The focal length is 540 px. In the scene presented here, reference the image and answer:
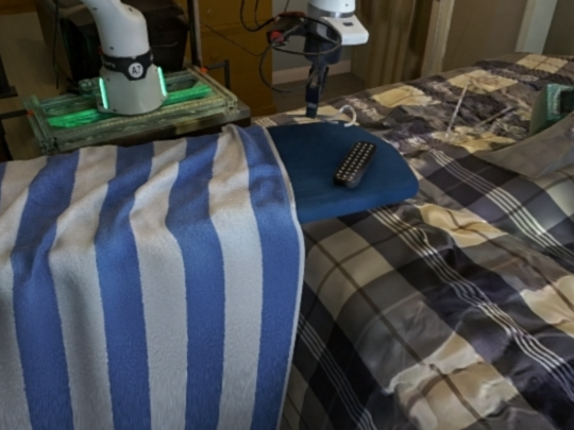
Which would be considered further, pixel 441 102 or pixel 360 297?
pixel 441 102

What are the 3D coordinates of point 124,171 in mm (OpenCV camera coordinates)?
(-282, -76, 932)

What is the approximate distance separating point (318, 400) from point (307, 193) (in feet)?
1.348

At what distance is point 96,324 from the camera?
820 millimetres

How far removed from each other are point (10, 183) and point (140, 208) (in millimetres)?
244

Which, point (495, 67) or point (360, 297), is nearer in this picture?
point (360, 297)

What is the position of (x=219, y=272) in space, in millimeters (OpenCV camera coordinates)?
(-110, 94, 881)

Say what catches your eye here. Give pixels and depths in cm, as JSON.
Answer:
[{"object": "gray tapered panel", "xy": [557, 151], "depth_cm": 126.2}, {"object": "black remote", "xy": [355, 165], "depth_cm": 98.6}]

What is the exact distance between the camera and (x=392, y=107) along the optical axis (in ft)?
5.258

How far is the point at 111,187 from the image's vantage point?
0.889 m

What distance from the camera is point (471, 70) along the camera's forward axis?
1860 mm

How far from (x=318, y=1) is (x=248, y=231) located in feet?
1.443

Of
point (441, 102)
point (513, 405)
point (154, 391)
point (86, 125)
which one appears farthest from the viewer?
point (441, 102)

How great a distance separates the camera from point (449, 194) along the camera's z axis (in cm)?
127.7

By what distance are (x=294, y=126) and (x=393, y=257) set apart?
1.162 feet

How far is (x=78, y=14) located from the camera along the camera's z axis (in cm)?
152.2

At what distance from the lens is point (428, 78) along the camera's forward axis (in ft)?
5.996

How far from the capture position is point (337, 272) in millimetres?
1078
